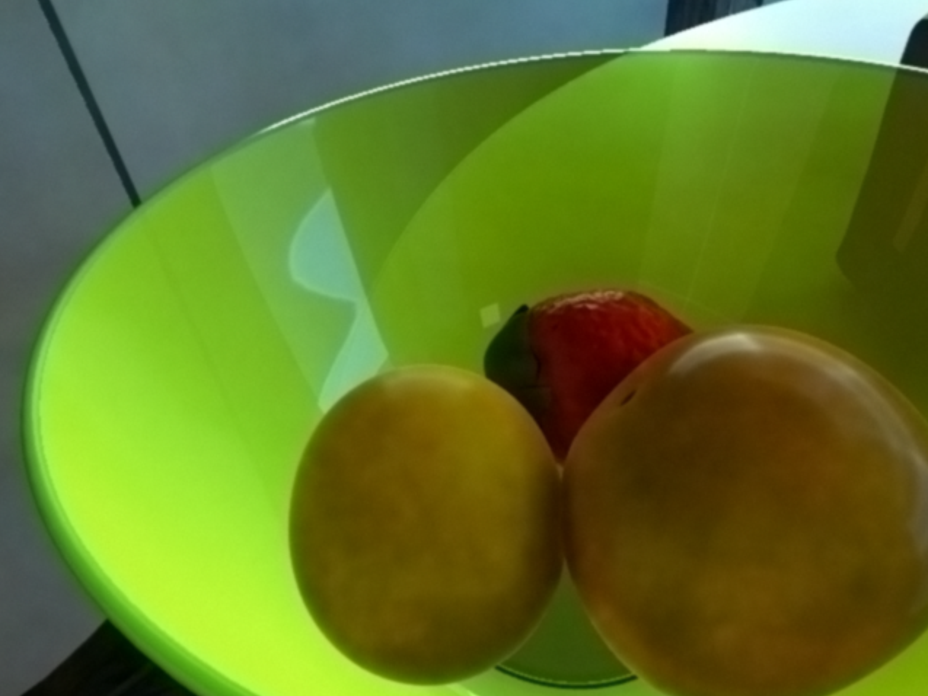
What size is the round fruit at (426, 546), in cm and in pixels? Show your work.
Actual span ≈ 5.4 cm
Endpoints: (416, 365), (434, 685)
Apparent span = sqrt((434 - 416)^2 + (685 - 365)^2) = 321 px
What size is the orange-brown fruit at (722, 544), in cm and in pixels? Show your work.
Actual span ≈ 5.4 cm
Endpoints: (600, 636), (911, 403)
Apparent span = sqrt((911 - 600)^2 + (636 - 403)^2) = 389 px
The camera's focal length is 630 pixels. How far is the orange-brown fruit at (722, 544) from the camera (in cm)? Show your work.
Distance from the camera = focal length * actual span / apparent span = 630 * 5.4 / 389 = 8.7 cm
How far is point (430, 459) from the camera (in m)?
0.098
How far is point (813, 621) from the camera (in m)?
0.081
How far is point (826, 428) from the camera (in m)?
0.082
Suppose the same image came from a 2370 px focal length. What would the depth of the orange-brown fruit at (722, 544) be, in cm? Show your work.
Distance from the camera = focal length * actual span / apparent span = 2370 * 5.4 / 389 = 32.9 cm
